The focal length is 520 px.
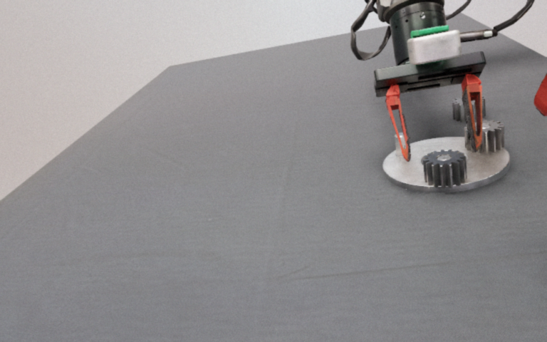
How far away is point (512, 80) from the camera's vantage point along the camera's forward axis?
82.8cm

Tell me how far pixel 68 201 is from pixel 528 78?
72.5cm

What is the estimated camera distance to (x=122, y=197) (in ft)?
2.300

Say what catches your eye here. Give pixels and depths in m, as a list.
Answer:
- gear [451, 170]: 0.519 m

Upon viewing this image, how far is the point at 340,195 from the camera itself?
577 millimetres

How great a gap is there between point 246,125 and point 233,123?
0.110ft

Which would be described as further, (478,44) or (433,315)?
(478,44)

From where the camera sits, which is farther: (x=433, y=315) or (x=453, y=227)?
(x=453, y=227)

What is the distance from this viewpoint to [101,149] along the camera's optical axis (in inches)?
36.50

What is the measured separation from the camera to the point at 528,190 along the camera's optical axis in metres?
0.507

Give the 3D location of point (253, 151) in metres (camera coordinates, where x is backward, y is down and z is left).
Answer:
(-0.764, -0.029, 0.029)

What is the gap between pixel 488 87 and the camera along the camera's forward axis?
823 mm

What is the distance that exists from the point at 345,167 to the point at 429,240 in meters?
0.202

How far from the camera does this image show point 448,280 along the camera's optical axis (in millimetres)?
406

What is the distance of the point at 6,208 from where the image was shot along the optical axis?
0.749 m

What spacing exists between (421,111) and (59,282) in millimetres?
547

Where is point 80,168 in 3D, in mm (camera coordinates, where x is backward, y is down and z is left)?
(-852, -4, 317)

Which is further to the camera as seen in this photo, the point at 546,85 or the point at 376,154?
the point at 376,154
